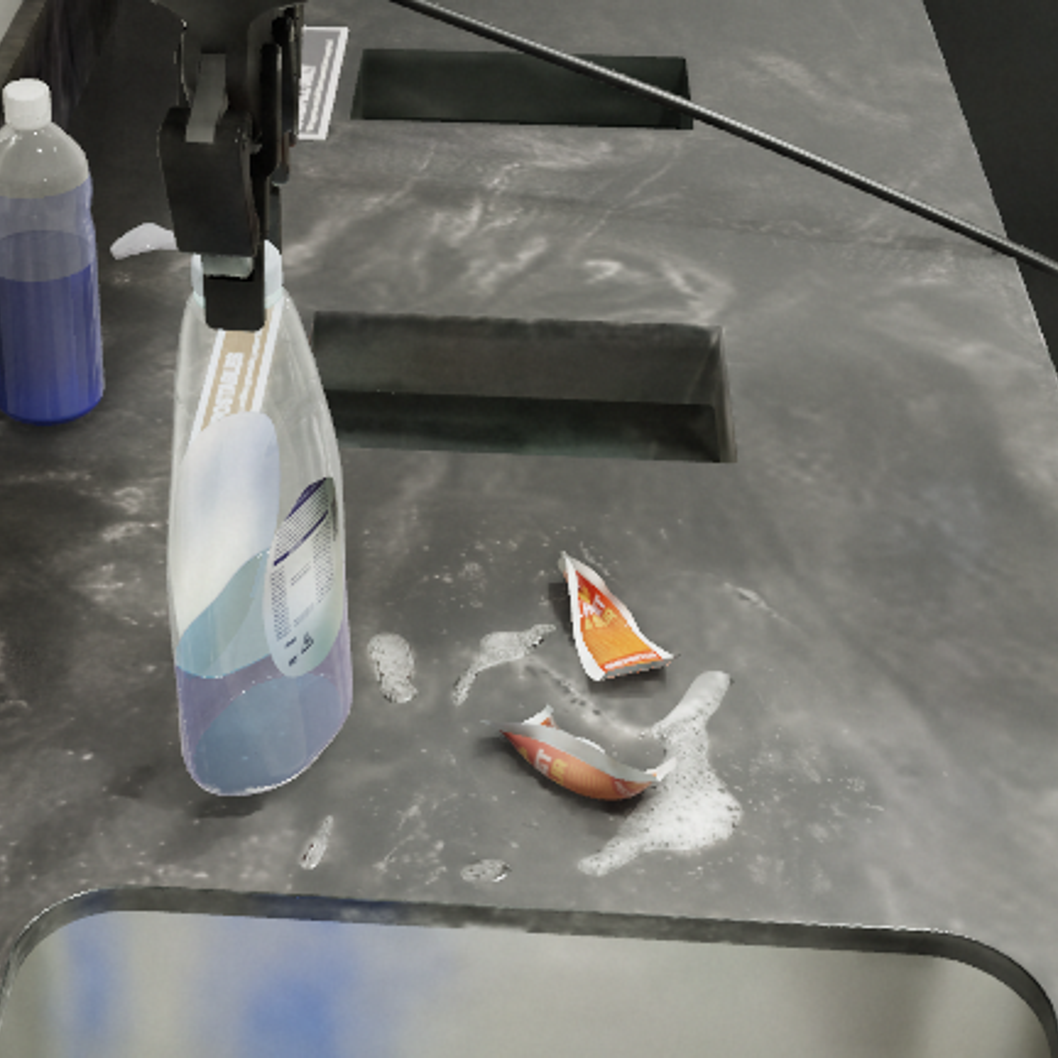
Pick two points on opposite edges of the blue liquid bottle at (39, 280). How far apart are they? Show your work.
Real size ~ 15.9 cm
Endpoints: (30, 130), (49, 425)
Apparent size = sqrt((49 - 30)**2 + (425 - 130)**2) = 296 px
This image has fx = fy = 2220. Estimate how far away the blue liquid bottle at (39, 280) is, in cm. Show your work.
Distance = focal length * real size / apparent size = 2220 * 15.9 / 296 = 119.2 cm
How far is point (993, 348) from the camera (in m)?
1.24
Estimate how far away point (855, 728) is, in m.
0.97
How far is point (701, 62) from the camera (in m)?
1.58
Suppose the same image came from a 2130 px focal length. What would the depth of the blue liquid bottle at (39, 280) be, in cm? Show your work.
Distance = focal length * real size / apparent size = 2130 * 15.9 / 296 = 114.4 cm
